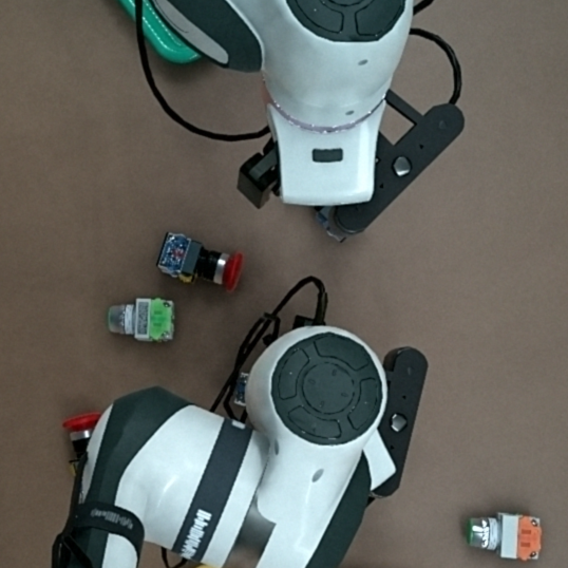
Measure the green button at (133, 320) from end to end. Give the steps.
True size ≈ 6.3 cm
Endpoints: (108, 320), (173, 320)
Apparent size = 173 − 108 = 65 px
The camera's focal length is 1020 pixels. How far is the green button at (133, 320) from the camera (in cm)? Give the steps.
Depth = focal length × true size / apparent size = 1020 × 6.3 / 65 = 98.9 cm
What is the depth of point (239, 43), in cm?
61.1
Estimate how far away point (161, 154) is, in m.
1.024
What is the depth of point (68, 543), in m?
0.571
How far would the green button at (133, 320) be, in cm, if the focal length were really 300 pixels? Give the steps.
Depth = focal length × true size / apparent size = 300 × 6.3 / 65 = 29.1 cm
